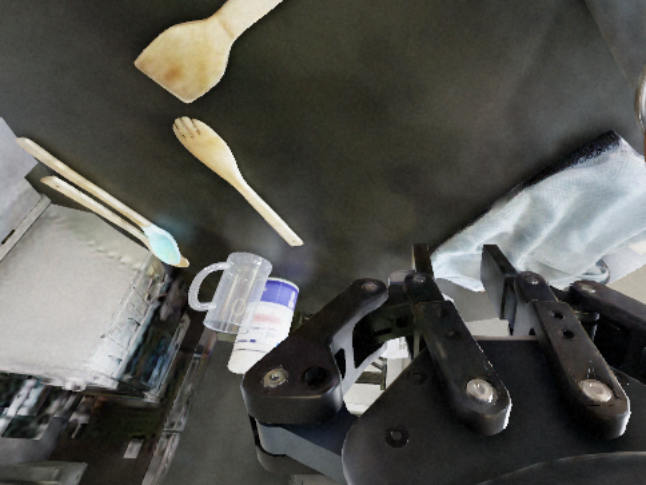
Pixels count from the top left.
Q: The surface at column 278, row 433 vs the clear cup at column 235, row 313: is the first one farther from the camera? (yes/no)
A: no
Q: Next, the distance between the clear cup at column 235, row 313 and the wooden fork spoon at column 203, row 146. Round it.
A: around 34 cm
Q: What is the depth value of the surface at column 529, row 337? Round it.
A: around 9 cm
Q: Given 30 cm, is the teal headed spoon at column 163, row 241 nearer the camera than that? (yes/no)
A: no
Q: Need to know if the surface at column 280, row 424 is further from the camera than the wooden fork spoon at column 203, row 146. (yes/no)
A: no
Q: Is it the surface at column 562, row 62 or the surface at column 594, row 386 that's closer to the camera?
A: the surface at column 594, row 386
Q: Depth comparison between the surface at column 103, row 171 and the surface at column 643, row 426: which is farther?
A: the surface at column 103, row 171
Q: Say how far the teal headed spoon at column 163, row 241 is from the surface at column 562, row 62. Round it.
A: around 75 cm
